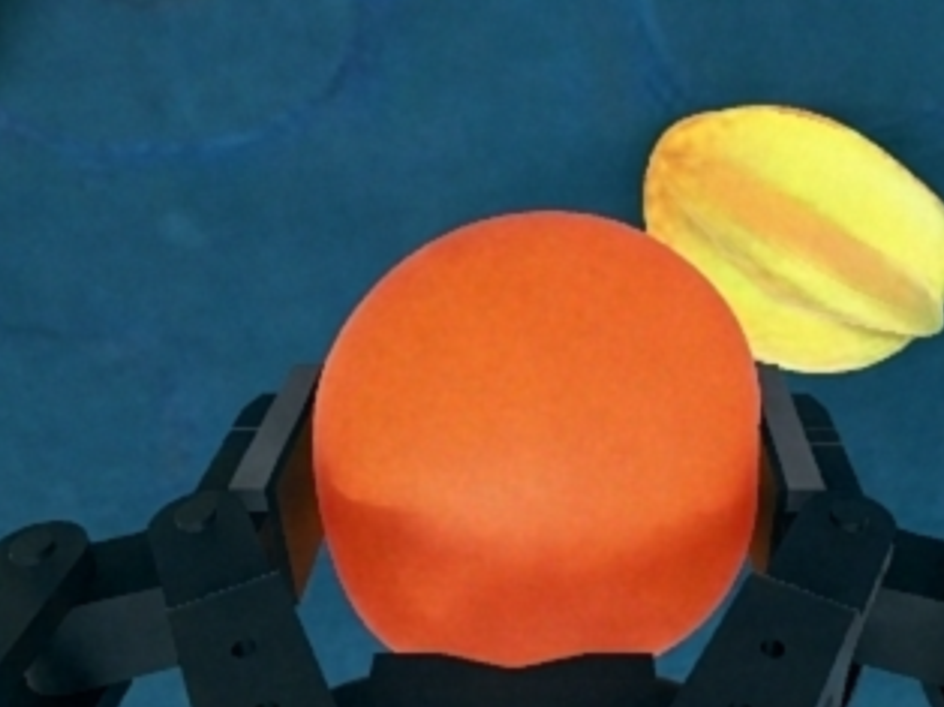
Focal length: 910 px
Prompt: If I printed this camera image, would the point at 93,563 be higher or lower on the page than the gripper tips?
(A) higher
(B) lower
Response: B

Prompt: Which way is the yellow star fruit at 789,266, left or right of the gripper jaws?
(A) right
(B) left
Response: A

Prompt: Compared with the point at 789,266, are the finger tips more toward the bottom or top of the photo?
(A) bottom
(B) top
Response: A

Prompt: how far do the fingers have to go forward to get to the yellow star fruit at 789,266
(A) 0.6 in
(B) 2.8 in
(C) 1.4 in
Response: B

